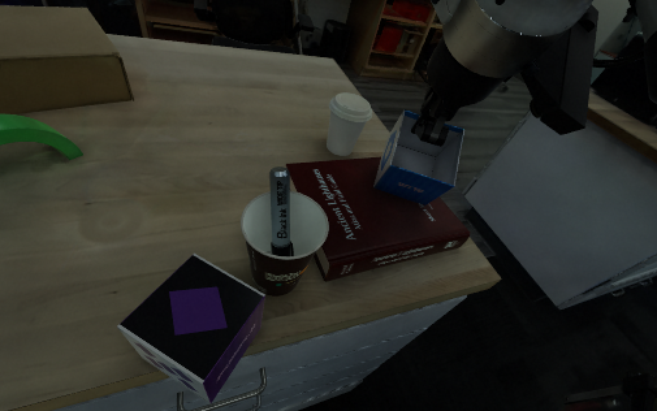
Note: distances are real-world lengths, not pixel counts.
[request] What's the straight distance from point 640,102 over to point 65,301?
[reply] around 76.4 inches
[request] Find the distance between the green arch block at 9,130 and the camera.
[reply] around 13.4 inches
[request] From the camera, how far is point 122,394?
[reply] around 11.6 inches
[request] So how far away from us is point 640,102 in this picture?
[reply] around 48.2 inches
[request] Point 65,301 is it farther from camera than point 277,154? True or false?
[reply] false
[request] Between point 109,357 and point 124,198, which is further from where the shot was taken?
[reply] point 124,198
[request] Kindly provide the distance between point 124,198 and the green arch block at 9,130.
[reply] around 5.4 inches
